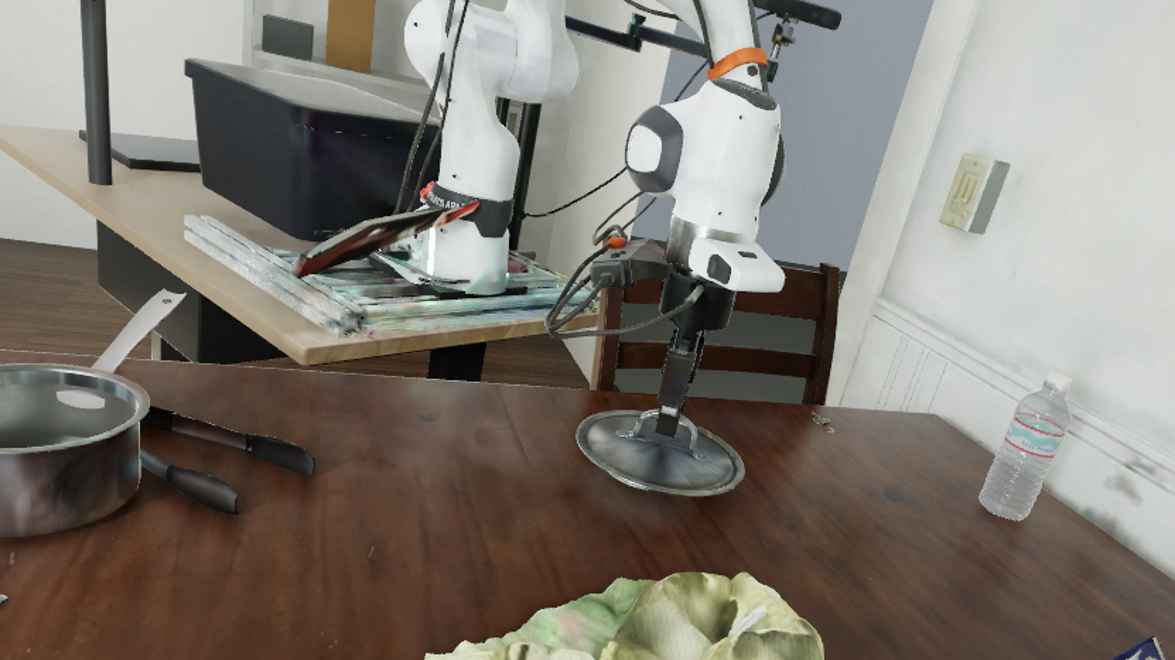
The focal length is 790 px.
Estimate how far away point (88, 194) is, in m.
1.296
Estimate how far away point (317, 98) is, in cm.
124.0
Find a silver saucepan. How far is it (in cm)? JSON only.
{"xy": [81, 443], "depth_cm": 56.3}
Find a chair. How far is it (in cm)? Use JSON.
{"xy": [799, 289], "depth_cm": 126.4}
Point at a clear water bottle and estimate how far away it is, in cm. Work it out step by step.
Pixel: (1031, 423)
Edge pixels: (1000, 515), (1053, 391)
Apparent span = √((1053 − 1000)² + (515 − 391)²) = 135 px
Physical span ≈ 17.0 cm
Depth = focal length × physical span ÷ apparent span = 790 × 17.0 ÷ 135 = 99.5 cm
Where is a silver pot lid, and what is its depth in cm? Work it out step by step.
Pixel: (618, 445)
Edge pixels: (576, 430), (744, 472)
Apparent span = √((744 − 576)² + (472 − 430)²) = 173 px
Physical span ≈ 19.2 cm
Depth = focal length × physical span ÷ apparent span = 790 × 19.2 ÷ 173 = 87.7 cm
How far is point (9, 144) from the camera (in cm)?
144.9
